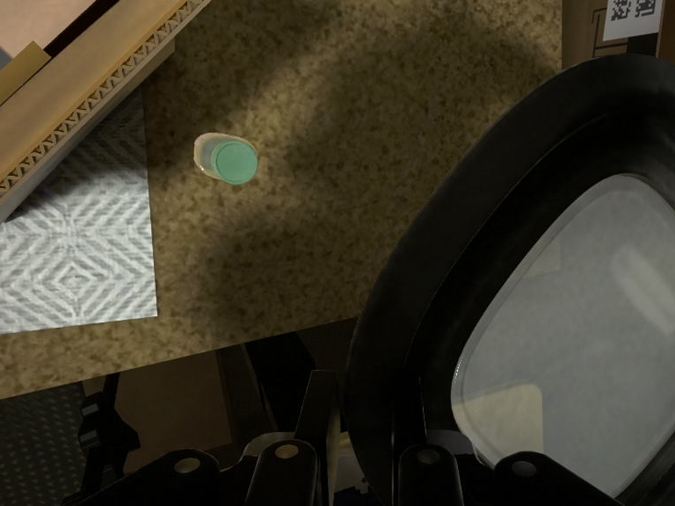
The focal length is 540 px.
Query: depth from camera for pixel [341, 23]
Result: Close to 415 mm.
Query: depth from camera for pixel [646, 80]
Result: Close to 156 mm.
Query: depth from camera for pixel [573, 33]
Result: Close to 481 mm.
